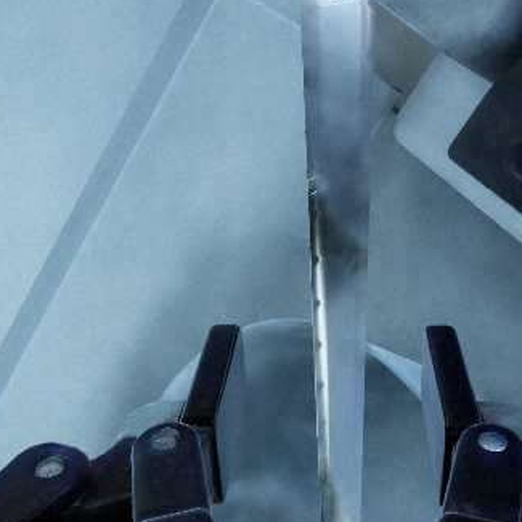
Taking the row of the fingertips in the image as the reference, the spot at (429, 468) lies below it.
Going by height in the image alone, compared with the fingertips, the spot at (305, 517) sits lower.
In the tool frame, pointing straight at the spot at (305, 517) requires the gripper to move down.
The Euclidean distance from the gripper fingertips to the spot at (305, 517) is 15 cm.
